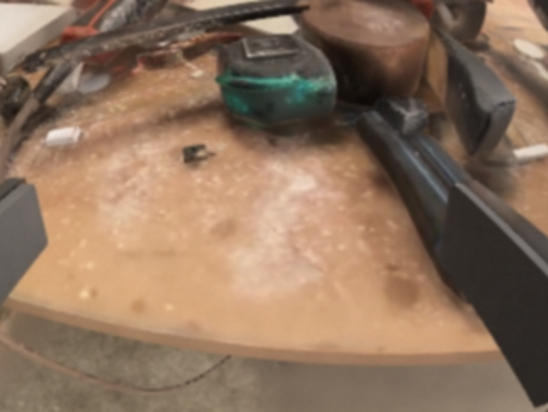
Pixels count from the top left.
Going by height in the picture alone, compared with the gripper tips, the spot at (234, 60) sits higher.
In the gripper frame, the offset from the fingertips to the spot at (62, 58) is 10.8 centimeters left, 2.0 centimeters up and 15.1 centimeters forward.
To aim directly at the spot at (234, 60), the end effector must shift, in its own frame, up.
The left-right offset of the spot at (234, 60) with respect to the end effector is 0.8 centimeters left.
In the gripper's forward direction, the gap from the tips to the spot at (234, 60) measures 15.6 centimeters.
